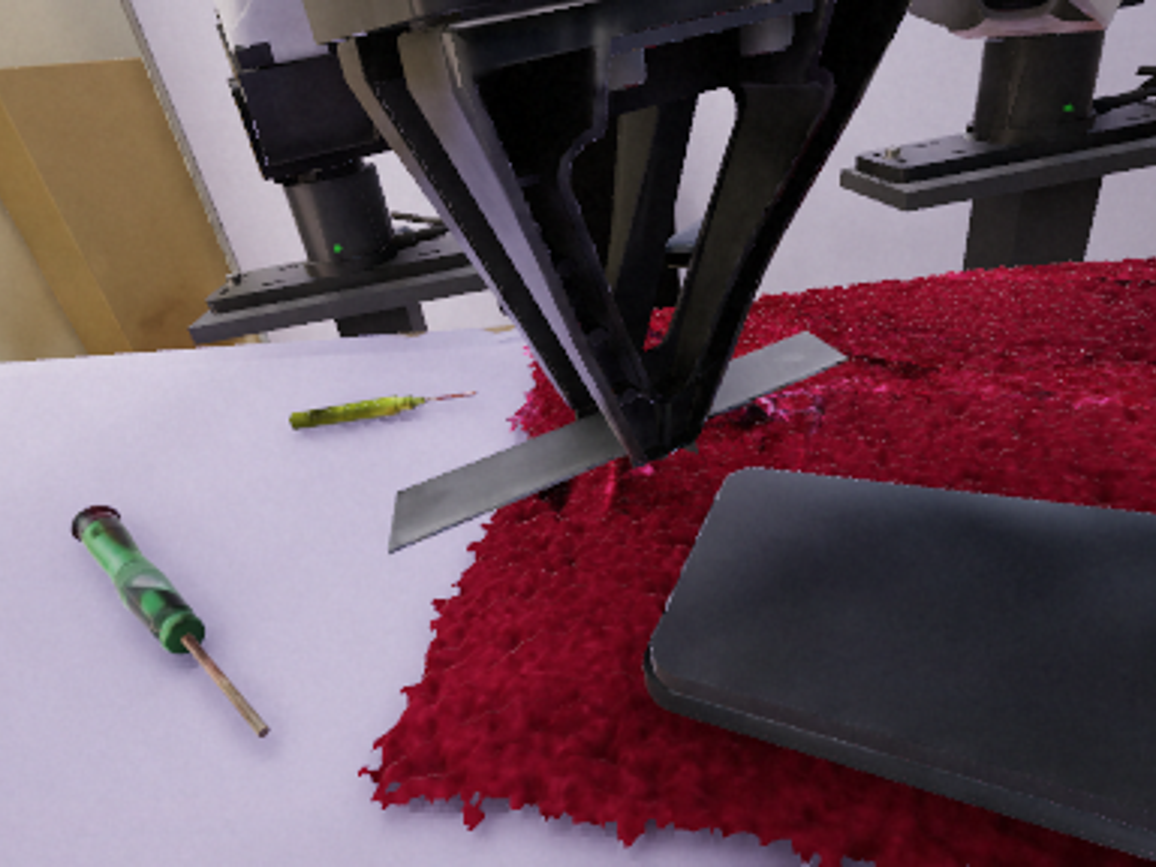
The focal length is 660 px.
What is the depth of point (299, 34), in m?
0.347
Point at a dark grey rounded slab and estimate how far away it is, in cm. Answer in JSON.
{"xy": [1043, 624], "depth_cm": 12.1}
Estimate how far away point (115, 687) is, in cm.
17.6
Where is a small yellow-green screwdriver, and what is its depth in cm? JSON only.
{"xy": [386, 407], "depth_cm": 28.2}
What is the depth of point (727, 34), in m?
0.089
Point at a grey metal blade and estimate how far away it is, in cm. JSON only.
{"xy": [546, 462], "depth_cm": 12.4}
